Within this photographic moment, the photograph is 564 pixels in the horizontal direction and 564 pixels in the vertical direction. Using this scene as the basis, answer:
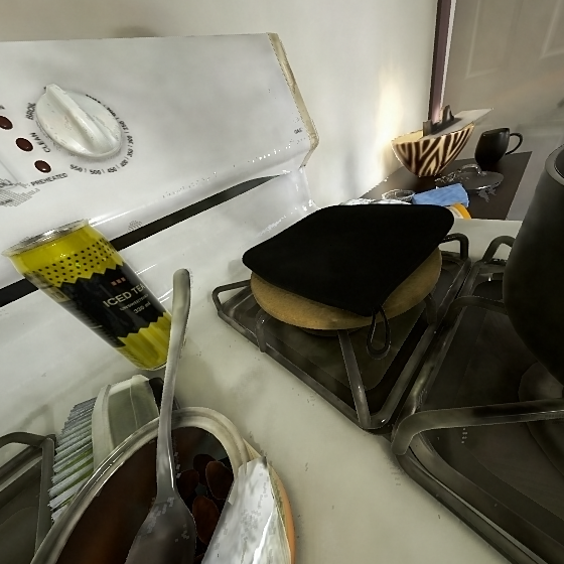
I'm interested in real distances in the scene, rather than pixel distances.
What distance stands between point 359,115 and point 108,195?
3.112 ft

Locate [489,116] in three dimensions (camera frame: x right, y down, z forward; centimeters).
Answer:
(104.2, -82.2, 100.7)

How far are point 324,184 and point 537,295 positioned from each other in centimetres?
78.7

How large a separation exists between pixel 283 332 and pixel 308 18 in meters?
0.840

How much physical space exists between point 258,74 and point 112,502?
1.424ft

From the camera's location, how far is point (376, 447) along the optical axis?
12.7cm

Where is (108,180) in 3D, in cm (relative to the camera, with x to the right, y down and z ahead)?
(-16.5, -9.7, 21.2)

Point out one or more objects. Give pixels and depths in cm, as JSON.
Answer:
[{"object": "yellow black drink can", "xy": [67, 275], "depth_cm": 16.1}, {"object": "black square pot holder", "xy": [356, 261], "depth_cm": 17.9}, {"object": "dark mug", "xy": [496, 142], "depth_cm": 77.1}, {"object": "oven knob", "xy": [96, 128], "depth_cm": 18.7}, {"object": "grate", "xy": [434, 418], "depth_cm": 9.8}]

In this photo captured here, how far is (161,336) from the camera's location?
218mm

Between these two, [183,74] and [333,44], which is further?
[333,44]

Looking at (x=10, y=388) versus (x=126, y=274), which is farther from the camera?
(x=10, y=388)

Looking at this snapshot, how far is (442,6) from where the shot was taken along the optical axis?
995mm

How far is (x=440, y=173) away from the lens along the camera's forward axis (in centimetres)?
89.3

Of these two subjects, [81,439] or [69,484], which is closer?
[69,484]

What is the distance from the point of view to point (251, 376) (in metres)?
0.193

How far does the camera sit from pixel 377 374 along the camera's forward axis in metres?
0.178

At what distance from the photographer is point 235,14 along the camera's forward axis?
45.6 cm

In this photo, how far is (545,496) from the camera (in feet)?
0.343
